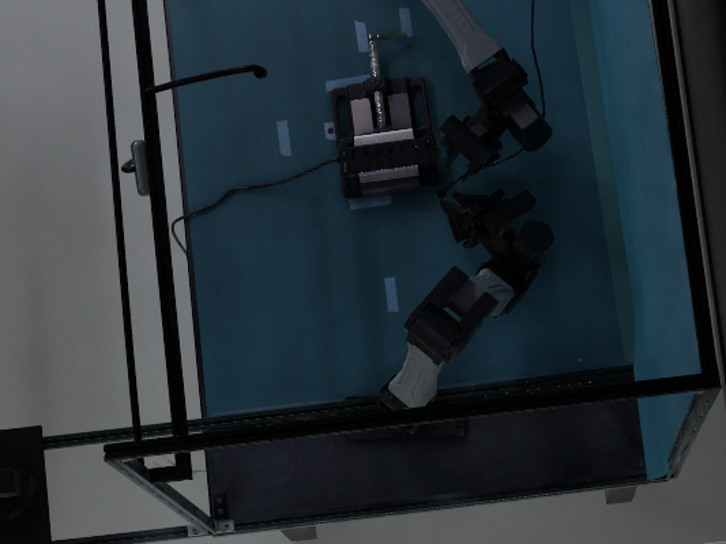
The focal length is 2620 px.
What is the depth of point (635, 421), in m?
4.369
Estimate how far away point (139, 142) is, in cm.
414.9
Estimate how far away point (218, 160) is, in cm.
448.0
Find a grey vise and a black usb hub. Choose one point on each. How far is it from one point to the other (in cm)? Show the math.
Grey vise: at (399, 127), depth ~ 444.6 cm
Black usb hub: at (386, 160), depth ~ 441.0 cm
Difference in the image plane ~ 6.1 cm
Depth difference = 444.6 - 441.0 = 3.6 cm
Straight-line distance = sqrt(difference in the image plane**2 + depth difference**2) = sqrt(6.1**2 + 3.6**2) = 7.1 cm
